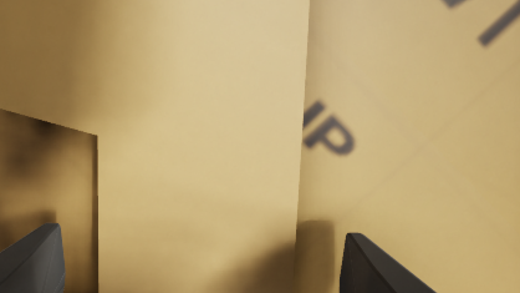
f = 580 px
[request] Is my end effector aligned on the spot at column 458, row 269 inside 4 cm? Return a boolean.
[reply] false
